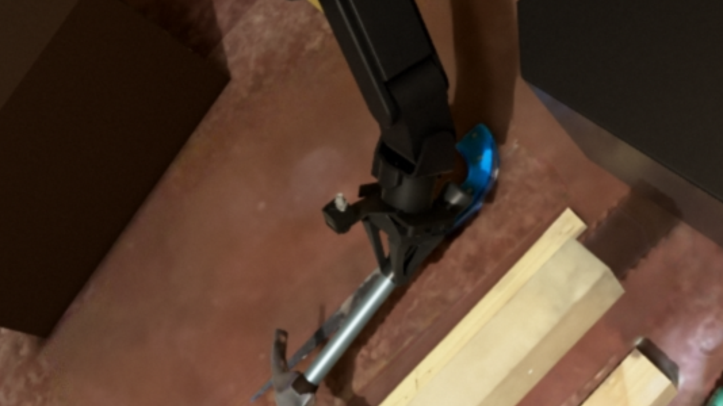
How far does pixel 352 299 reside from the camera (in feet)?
3.647

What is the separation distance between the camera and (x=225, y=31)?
145.0 cm

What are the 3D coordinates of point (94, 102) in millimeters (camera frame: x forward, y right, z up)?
(1258, -399, 151)

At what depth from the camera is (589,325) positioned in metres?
0.608

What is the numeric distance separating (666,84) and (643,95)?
2.1 cm

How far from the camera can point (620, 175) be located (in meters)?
0.894

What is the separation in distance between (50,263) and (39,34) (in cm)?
37.4

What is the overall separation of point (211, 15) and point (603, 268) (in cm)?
107.5

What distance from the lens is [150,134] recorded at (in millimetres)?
1351

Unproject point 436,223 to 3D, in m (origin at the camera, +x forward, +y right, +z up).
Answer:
(0.896, 0.081, -0.022)

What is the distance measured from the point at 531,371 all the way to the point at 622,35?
334 mm

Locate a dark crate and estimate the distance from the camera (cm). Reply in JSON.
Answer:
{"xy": [23, 92], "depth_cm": 118.1}

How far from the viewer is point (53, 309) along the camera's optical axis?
1.399 meters

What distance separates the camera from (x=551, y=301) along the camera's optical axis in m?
0.585

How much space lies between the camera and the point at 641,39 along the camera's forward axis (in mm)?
739
